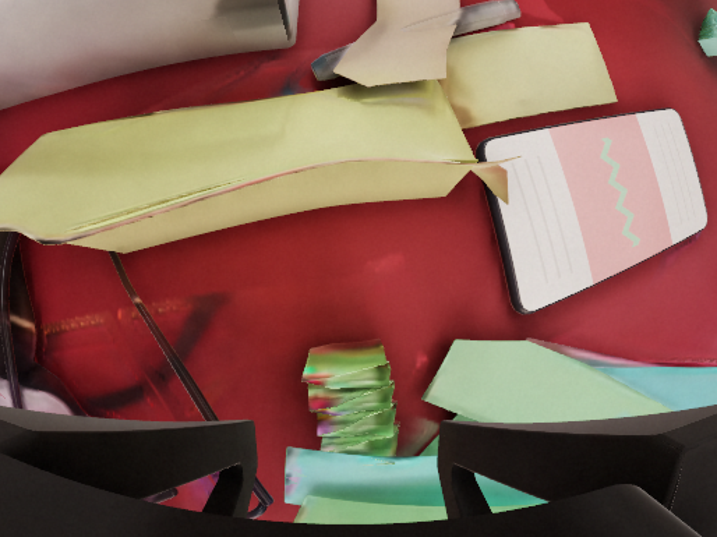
What depth does the camera see the green paper spring at (356, 391) at? Answer: 14.2 cm.
What depth does the camera see the thin dark rod at (198, 396) at? Answer: 13.5 cm.
What depth does the camera see the small yellow paper sheet at (477, 76) at? Answer: 16.2 cm.
What depth does the camera see the spot at pixel (654, 526) at? Answer: 1.4 cm.
What depth does the camera see the phone at (582, 184) at? Answer: 15.9 cm.
